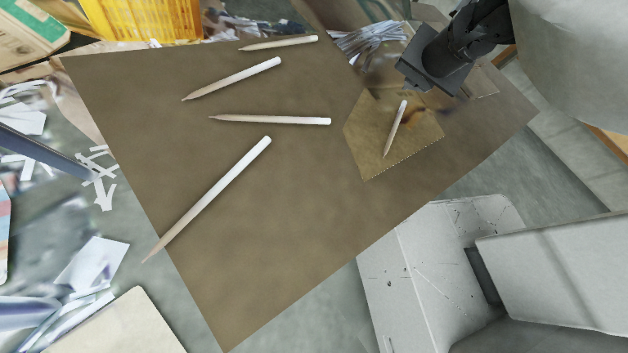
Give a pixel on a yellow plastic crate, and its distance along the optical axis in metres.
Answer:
(186, 15), 0.699 metres

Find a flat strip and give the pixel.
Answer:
[365,28]

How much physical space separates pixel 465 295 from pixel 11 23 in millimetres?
1330

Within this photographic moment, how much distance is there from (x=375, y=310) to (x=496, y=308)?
0.263m

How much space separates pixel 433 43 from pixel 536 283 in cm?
45.0

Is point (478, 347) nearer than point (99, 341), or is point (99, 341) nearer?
point (478, 347)

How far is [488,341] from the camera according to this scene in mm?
371

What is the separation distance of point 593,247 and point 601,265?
0.025 meters

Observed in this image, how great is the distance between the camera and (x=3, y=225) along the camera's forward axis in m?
0.416

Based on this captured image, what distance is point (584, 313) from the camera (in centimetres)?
32.5

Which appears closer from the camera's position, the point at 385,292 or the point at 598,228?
the point at 598,228

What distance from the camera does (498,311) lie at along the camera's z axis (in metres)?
0.465

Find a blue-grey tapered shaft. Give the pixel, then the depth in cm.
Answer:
(28, 143), 34.7 cm

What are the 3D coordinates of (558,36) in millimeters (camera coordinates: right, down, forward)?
(148, -85, 127)

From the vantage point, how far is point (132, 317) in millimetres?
425

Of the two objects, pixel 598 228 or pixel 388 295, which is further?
pixel 388 295

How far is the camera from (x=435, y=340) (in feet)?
1.253

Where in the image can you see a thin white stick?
(401,109)

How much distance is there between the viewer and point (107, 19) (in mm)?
610

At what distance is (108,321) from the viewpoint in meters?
0.410

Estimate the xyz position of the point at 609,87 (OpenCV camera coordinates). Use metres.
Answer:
(0.168, -0.050, 0.119)
